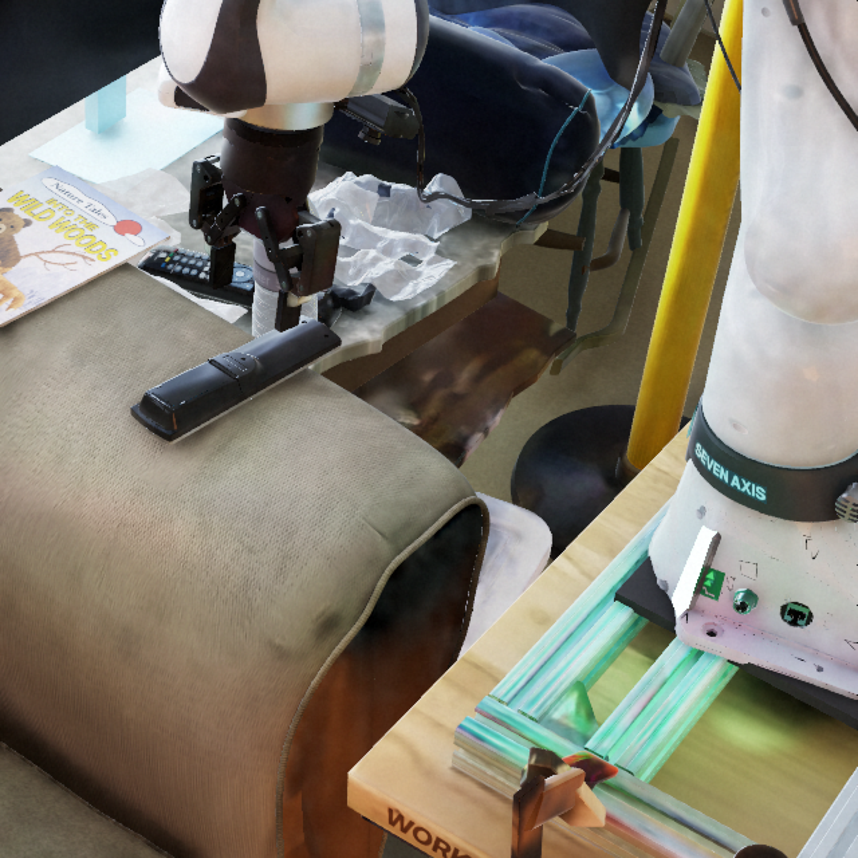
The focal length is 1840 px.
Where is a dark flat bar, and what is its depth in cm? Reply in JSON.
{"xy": [239, 366], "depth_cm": 149.2}
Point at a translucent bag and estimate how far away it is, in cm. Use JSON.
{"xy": [369, 268], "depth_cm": 182.7}
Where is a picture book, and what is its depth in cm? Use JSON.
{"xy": [51, 207], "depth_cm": 167.9}
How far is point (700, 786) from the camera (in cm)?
119.4
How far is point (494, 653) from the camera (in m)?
1.28
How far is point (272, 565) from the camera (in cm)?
140.5
